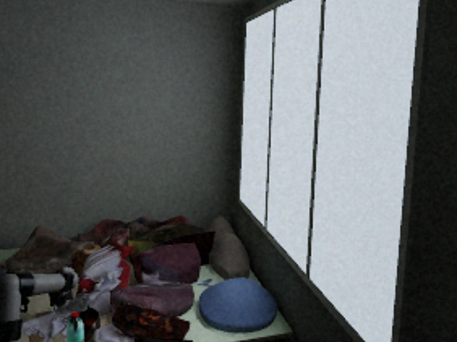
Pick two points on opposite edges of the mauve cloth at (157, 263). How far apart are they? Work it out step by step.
Actual size: about 40.5 cm
Opposite edges: (132, 263), (200, 263)
Size in the image = 200 - 132 = 68 px
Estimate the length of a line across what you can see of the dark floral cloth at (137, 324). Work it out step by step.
Actual size: about 37.1 cm
Opposite edges: (112, 318), (184, 336)
Size in the image = sqrt((184 - 112)^2 + (336 - 318)^2) = 74 px
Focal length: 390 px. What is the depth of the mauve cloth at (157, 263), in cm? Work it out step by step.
Distance from the camera = focal length * actual size / size in the image = 390 * 40.5 / 68 = 232.3 cm
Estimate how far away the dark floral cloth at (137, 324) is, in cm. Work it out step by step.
Distance from the camera = focal length * actual size / size in the image = 390 * 37.1 / 74 = 195.5 cm
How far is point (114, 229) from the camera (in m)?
2.812
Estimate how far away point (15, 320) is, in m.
1.332
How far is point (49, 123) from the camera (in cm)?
276.0
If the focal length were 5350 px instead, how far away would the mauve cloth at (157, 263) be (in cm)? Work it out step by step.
Distance from the camera = focal length * actual size / size in the image = 5350 * 40.5 / 68 = 3186.4 cm
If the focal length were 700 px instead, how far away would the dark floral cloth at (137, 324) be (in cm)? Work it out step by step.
Distance from the camera = focal length * actual size / size in the image = 700 * 37.1 / 74 = 350.9 cm
